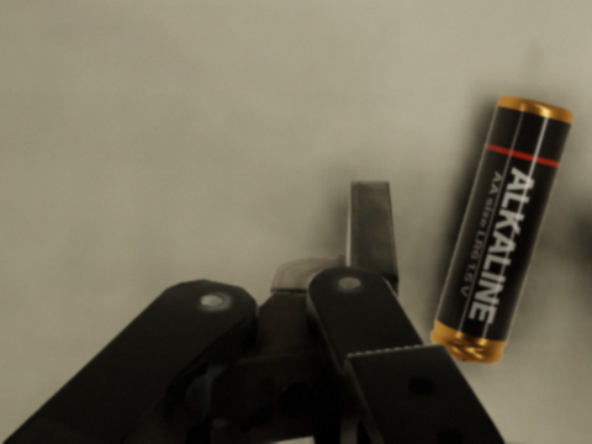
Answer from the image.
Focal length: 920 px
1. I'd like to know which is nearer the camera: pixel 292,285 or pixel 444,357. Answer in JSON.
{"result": "pixel 444,357"}
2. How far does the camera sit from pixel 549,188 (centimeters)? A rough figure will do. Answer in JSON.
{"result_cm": 17}
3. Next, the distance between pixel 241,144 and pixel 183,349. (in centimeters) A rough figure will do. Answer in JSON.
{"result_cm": 8}
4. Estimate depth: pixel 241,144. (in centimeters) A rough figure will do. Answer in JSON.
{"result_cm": 18}
